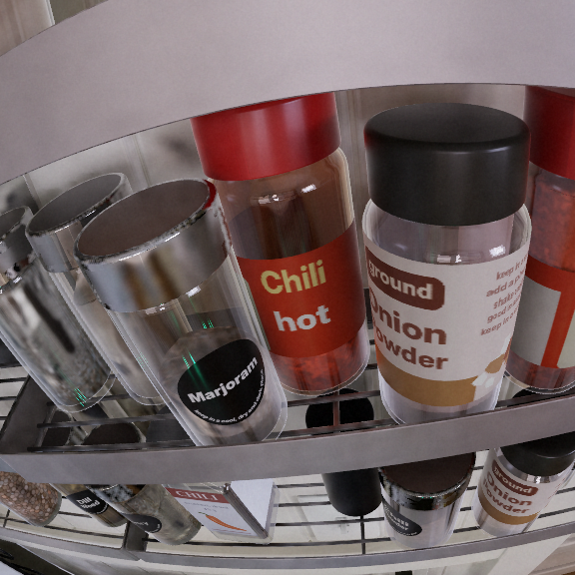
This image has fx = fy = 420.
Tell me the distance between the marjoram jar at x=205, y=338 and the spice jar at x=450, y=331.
Roughly 6.4cm.

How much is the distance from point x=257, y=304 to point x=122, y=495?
Roughly 13.8cm.

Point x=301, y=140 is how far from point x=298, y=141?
Roughly 0.1cm.

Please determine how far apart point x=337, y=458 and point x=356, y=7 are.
Roughly 13.1cm.

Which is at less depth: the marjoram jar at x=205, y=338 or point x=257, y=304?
The marjoram jar at x=205, y=338.

